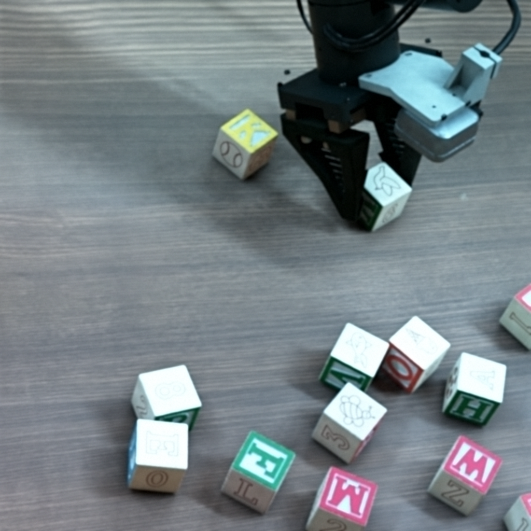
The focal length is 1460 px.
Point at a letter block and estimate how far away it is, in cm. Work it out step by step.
Position in the image: (167, 448)
Edges: (155, 490), (161, 422)
Size in pixels = √((161 − 155)² + (490 − 422)²) = 68 px
Physical size ≈ 4.1 cm
Depth = focal length × physical size / size in pixels = 1460 × 4.1 / 68 = 88.0 cm
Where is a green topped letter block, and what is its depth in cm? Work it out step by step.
Position in the image: (258, 451)
Edges: (241, 502), (273, 441)
Size in pixels = √((273 − 241)² + (502 − 441)²) = 69 px
Physical size ≈ 4.1 cm
Depth = focal length × physical size / size in pixels = 1460 × 4.1 / 69 = 86.8 cm
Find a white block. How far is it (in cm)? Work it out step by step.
Position in the image: (344, 430)
Edges: (329, 449), (368, 396)
Size in pixels = √((368 − 329)² + (449 − 396)²) = 66 px
Physical size ≈ 4.1 cm
Depth = focal length × physical size / size in pixels = 1460 × 4.1 / 66 = 90.7 cm
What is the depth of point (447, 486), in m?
0.900
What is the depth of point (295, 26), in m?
1.148
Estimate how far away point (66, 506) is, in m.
0.850
